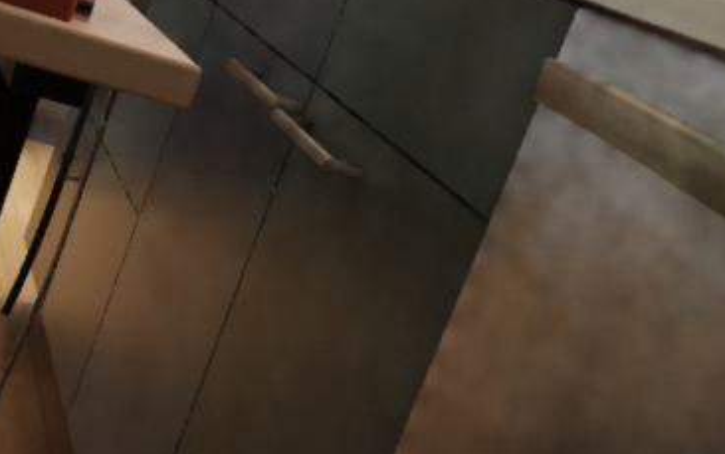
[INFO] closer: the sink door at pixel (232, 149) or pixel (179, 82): pixel (179, 82)
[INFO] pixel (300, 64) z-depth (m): 1.26
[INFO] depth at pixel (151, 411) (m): 1.40
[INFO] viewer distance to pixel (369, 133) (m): 1.06
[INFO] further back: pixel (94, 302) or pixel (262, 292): pixel (94, 302)
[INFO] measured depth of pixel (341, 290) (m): 1.02
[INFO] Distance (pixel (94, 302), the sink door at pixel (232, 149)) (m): 0.48
